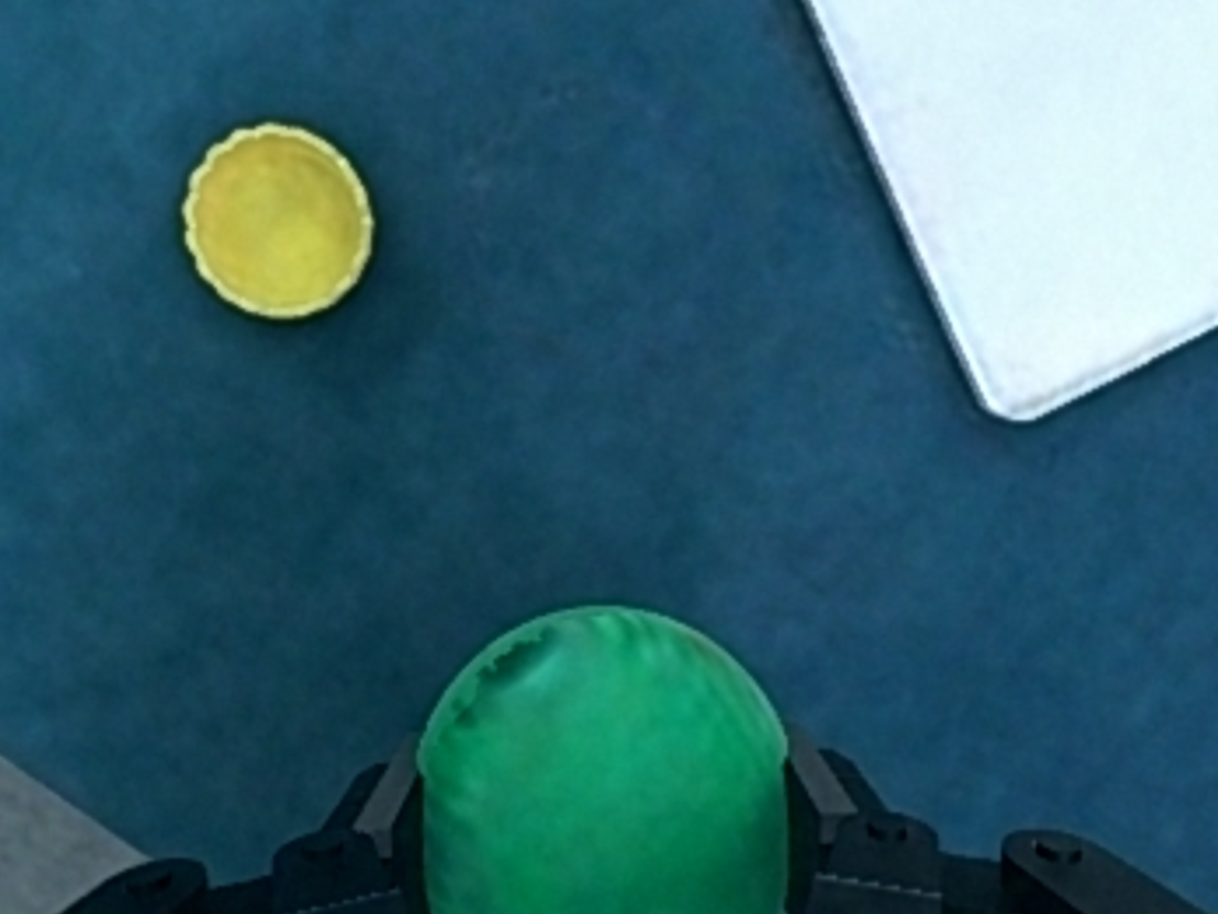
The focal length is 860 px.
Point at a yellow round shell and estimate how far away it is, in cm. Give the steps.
Pixel: (278, 183)
Endpoints: (278, 126), (278, 315)
Apparent size = 315 − 126 = 189 px
Actual size ≈ 4.7 cm
Depth = focal length × actual size / apparent size = 860 × 4.7 / 189 = 21.4 cm
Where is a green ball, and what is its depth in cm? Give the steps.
Pixel: (666, 768)
Endpoints: (423, 803), (786, 803)
Apparent size = 786 − 423 = 363 px
Actual size ≈ 5.2 cm
Depth = focal length × actual size / apparent size = 860 × 5.2 / 363 = 12.3 cm
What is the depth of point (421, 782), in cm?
12.6
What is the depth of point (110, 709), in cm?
25.9
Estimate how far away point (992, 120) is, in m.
0.227
